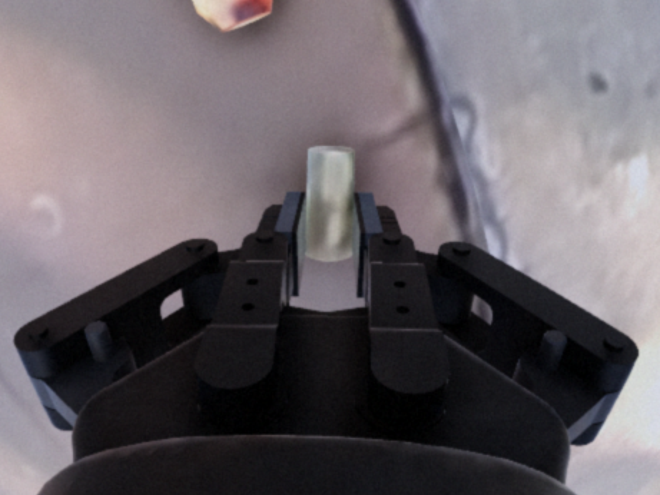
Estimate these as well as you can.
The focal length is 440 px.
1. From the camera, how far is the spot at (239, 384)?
2.4 inches
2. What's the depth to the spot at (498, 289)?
3.8 inches
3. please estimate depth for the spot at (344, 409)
2.6 inches
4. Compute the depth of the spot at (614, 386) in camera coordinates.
2.9 inches
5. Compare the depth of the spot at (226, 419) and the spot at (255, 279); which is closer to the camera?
The spot at (226, 419)
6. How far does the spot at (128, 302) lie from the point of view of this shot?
3.5 inches
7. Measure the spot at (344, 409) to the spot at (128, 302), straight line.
2.1 inches
